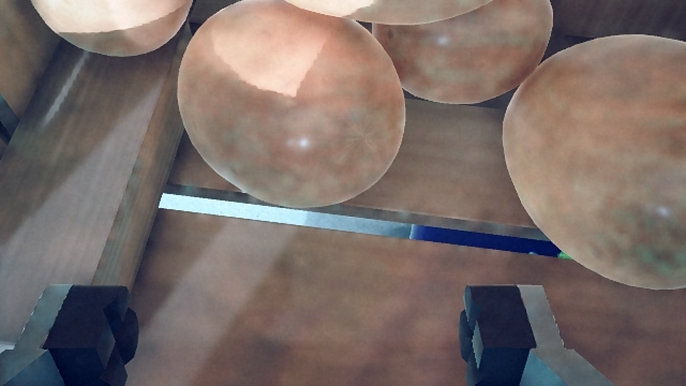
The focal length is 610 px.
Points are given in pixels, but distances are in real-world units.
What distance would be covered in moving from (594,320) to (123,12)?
0.497 feet

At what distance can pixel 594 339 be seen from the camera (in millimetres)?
171

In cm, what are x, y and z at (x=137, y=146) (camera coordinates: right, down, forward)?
(-5.7, -1.3, 17.0)

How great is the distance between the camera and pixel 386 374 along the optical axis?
0.165 m

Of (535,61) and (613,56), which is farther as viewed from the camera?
(535,61)

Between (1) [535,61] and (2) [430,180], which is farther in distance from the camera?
(2) [430,180]

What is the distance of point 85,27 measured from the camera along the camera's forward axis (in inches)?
6.14

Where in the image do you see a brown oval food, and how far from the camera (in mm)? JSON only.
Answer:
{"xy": [254, 82], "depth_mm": 137}

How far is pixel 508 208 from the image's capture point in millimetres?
192

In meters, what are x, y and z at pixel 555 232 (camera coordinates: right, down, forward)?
(0.050, 0.009, 0.144)

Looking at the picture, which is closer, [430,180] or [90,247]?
[90,247]

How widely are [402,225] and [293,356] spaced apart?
57.5 centimetres

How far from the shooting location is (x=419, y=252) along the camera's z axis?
184 millimetres

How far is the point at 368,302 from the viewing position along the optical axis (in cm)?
17.6

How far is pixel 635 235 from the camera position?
12.6 centimetres

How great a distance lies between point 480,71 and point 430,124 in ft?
0.173

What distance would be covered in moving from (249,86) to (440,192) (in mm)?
81

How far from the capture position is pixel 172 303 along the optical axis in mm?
175
